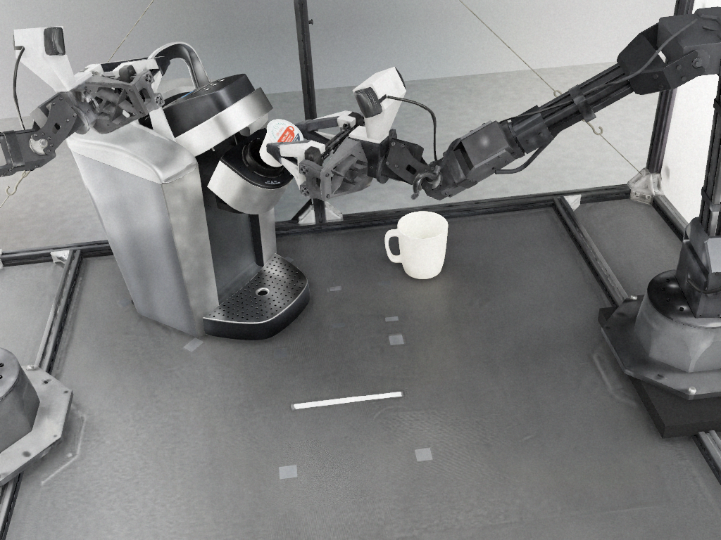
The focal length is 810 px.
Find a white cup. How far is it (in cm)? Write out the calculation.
Position in the image: (422, 257)
Endpoints: (416, 211), (416, 278)
Apparent span = 278 - 211 = 67 px
Real span: about 10.8 cm
Depth = focal length * real span / apparent span = 810 * 10.8 / 67 = 130.6 cm
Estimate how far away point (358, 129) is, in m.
0.974
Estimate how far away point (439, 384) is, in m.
1.109
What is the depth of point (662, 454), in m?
0.994
